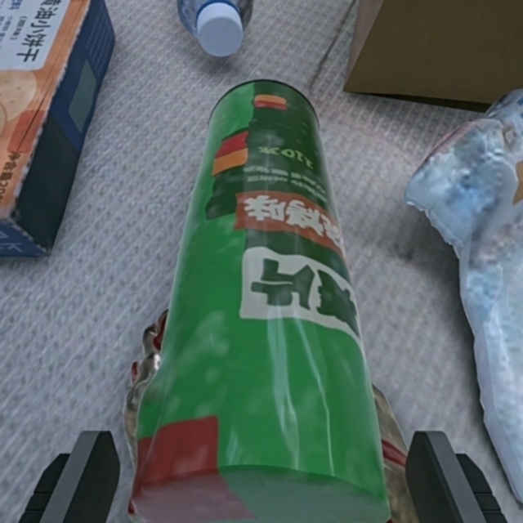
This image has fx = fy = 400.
- wrist image vertical delta from the gripper axis to point (x=431, y=108): Up: 56 mm
- point (x=110, y=32) along-axis offset from the gripper tips: 284 mm
- point (x=431, y=108) left/right of gripper: Right
